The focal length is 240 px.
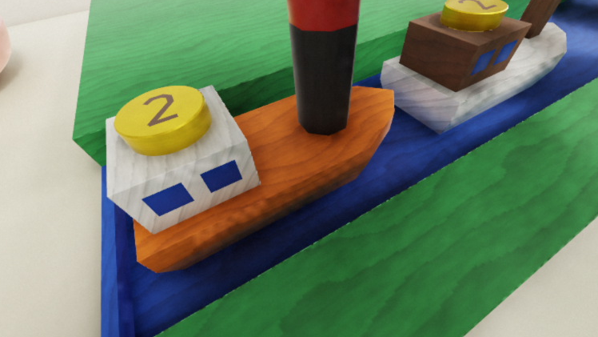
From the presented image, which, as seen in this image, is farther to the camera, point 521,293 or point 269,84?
point 269,84

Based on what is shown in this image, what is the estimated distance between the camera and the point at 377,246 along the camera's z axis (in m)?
0.048

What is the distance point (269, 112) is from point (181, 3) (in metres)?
0.158

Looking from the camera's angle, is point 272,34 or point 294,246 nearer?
point 294,246

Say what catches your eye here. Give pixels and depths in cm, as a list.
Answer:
- tug (284, 146): 7.3 cm
- yellow disc (477, 13): 7.5 cm
- yacht (460, 63): 7.9 cm

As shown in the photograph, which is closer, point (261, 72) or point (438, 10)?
point (261, 72)

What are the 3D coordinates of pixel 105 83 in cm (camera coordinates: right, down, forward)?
(-8.3, -3.7, 10.3)

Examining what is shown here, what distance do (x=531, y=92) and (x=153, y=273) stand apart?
6.69 inches

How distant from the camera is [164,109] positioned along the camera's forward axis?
5.2 centimetres

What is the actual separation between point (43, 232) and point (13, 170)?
0.050 meters

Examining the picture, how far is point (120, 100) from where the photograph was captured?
0.093m

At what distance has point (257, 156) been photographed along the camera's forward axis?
71 mm

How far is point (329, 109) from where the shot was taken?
0.067 metres

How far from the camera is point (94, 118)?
0.285ft

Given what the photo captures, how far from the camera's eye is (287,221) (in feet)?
0.250

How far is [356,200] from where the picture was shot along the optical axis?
0.079 m

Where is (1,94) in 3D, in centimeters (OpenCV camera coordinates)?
(-19.8, -5.0, 16.1)
